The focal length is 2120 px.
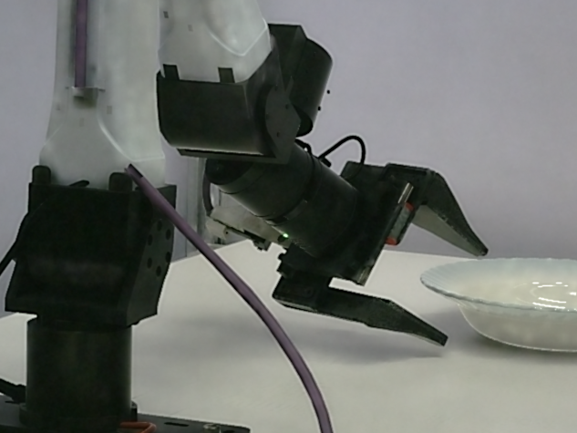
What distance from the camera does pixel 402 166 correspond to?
151.7cm

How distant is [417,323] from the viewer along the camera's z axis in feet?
4.919

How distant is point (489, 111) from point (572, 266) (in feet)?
0.999

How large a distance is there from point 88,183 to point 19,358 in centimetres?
28.2

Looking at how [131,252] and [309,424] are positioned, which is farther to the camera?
[309,424]

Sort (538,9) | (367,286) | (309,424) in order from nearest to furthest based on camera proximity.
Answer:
(309,424) < (367,286) < (538,9)

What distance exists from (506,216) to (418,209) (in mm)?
469

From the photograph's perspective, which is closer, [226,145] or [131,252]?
[131,252]

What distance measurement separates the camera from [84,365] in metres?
1.218

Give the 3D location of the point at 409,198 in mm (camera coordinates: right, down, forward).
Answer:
(86, -13, 1496)

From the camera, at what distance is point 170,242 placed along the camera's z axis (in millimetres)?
1254

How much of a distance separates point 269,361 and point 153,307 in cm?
26.0

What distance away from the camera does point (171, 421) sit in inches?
49.51

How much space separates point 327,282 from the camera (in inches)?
59.52

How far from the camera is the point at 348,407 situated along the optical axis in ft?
4.467

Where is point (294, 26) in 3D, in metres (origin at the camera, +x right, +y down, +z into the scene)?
(0.004, -0.131, 1.461)

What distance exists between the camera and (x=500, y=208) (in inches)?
77.41

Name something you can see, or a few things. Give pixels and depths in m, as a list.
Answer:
- white plate (564, 322): 1.517 m
